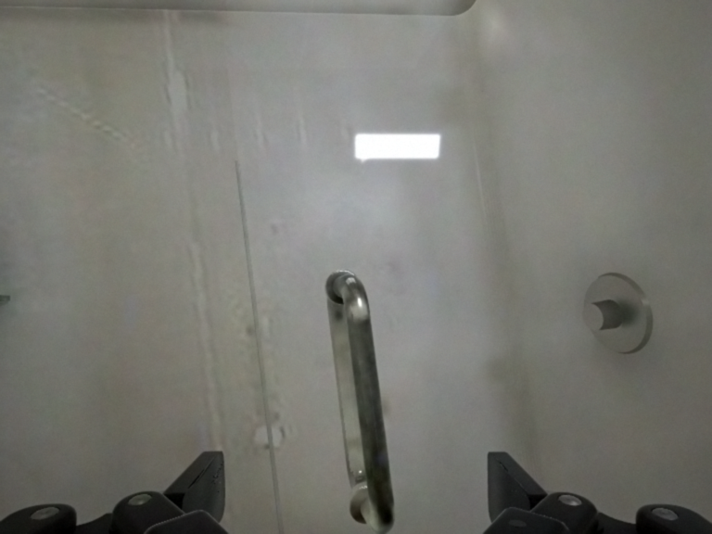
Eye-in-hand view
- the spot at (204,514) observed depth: 3.4in
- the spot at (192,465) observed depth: 5.2in
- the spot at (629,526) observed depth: 4.0in
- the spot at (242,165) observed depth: 46.1in
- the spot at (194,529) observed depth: 3.2in
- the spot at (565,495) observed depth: 4.2in
